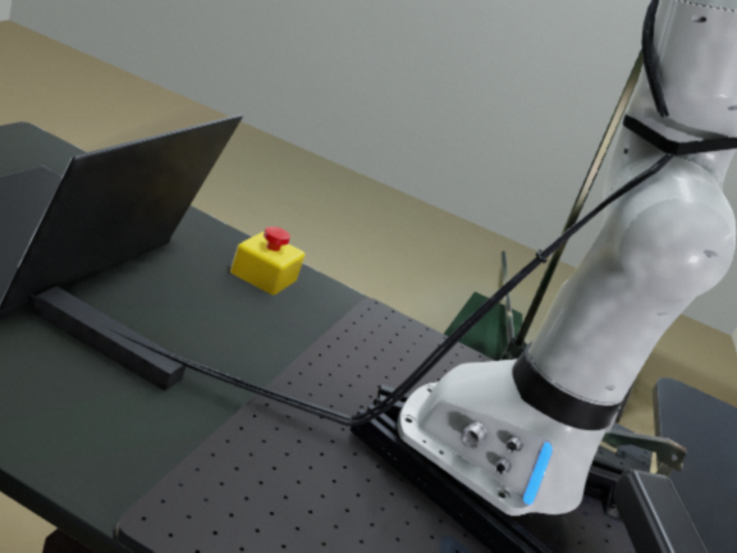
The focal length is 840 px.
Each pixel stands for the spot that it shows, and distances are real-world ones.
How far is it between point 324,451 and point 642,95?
503 mm

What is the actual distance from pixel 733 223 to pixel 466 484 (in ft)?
1.248

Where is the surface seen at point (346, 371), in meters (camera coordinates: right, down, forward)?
(-0.030, 0.125, 1.103)

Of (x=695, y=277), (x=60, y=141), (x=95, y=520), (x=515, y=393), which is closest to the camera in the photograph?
(x=695, y=277)

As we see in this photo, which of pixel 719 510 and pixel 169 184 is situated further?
pixel 719 510

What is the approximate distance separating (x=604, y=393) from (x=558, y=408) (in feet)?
0.159

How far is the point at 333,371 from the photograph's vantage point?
109.3cm

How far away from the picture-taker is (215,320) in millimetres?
1128

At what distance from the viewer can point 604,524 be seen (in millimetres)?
1005

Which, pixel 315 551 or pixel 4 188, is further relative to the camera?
pixel 4 188

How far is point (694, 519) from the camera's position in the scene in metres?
1.172

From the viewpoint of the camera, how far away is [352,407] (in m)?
1.038

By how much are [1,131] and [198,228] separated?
1.276ft

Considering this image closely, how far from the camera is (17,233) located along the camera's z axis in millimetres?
1116

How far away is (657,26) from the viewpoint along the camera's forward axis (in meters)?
0.744

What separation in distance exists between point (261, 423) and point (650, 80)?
54.4cm

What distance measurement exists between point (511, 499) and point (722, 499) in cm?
52.5

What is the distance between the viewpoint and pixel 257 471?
88.0 centimetres

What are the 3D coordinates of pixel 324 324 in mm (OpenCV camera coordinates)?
(-64, 70, 1217)

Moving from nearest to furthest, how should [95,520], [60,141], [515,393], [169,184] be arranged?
[95,520]
[515,393]
[169,184]
[60,141]

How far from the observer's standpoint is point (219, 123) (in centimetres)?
110.2

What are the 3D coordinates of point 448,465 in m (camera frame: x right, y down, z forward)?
(0.086, 0.203, 0.902)

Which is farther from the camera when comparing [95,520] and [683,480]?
[683,480]
